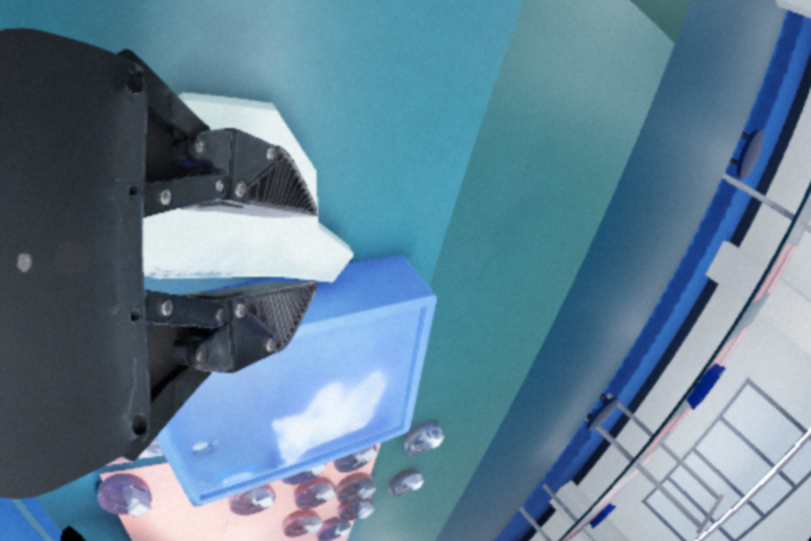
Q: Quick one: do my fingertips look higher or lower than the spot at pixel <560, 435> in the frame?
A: higher
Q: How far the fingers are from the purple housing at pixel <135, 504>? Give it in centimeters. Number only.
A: 37.4
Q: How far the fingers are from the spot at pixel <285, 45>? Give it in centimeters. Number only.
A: 15.3
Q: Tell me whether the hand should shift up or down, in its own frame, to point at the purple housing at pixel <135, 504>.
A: down
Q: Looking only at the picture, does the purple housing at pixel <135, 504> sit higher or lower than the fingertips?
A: lower
